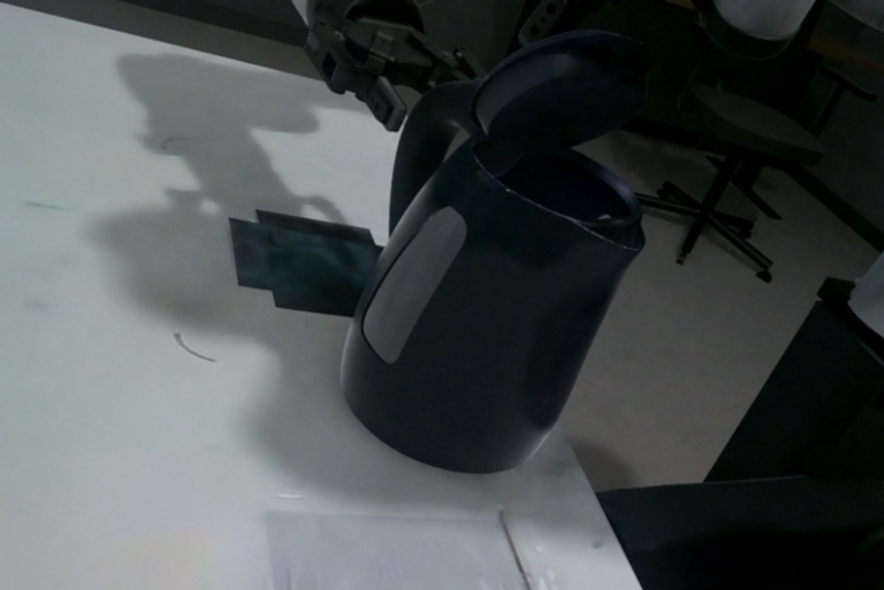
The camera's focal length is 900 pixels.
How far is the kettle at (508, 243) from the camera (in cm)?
55.4
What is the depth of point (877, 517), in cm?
104.5
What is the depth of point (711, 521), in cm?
96.2
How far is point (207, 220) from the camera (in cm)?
74.4
